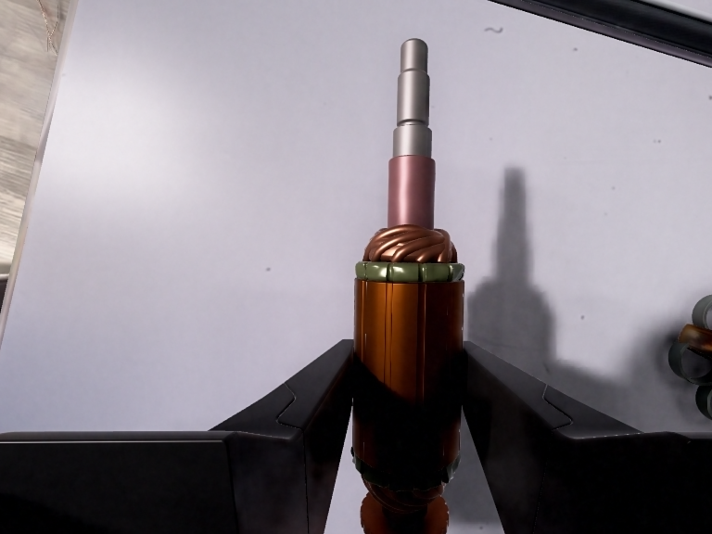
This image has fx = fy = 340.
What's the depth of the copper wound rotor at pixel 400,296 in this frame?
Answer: 3.3 inches
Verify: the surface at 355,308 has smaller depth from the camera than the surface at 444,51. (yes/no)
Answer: yes
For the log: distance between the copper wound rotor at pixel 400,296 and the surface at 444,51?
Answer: 5.1 inches
